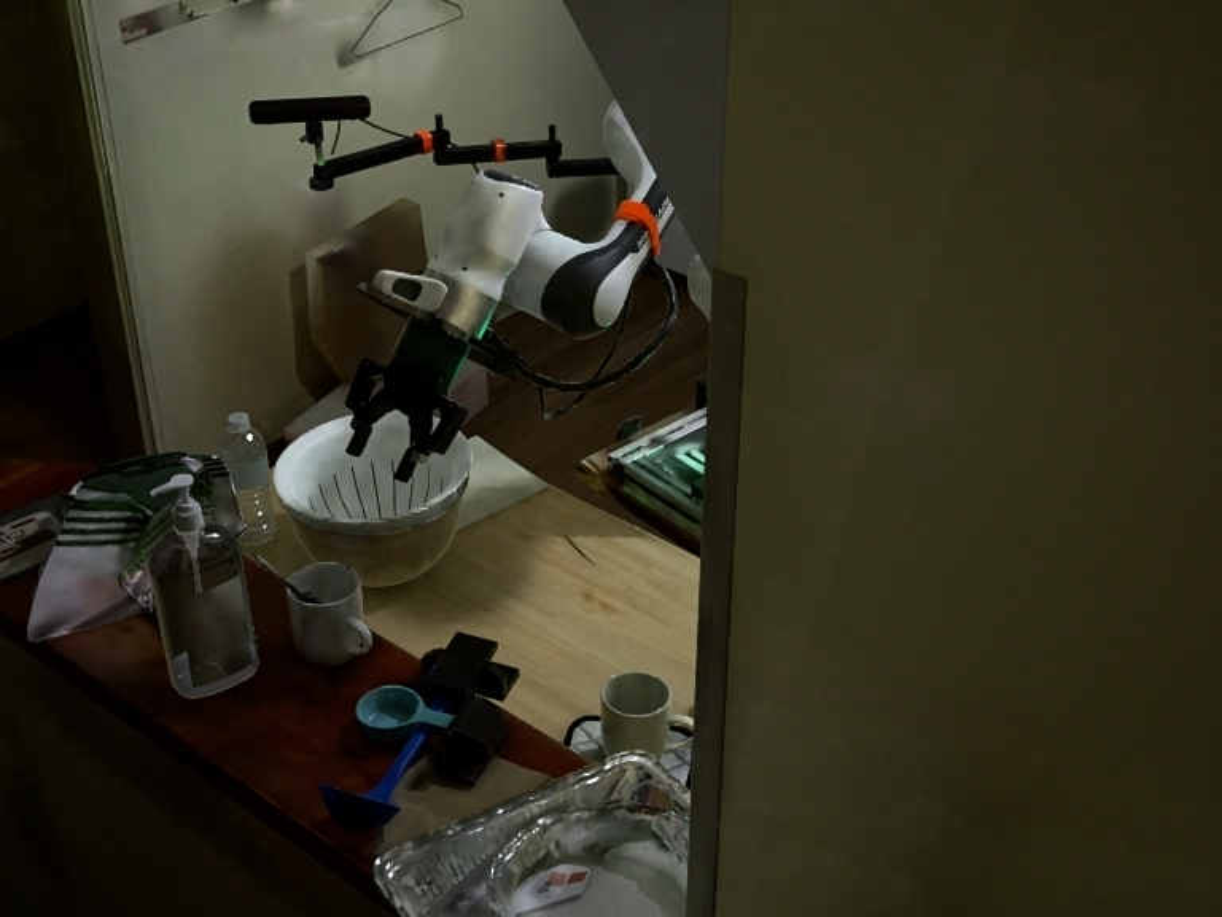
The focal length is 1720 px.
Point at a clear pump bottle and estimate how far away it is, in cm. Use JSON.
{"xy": [210, 637], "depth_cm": 186.9}
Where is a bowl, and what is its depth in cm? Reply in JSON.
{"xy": [389, 556], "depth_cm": 224.8}
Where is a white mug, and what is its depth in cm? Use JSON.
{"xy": [342, 615], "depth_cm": 190.7}
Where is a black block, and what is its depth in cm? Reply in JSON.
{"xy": [471, 651], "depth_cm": 190.9}
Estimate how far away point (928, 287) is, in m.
1.024
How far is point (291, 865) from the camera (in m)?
1.946
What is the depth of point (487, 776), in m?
1.806
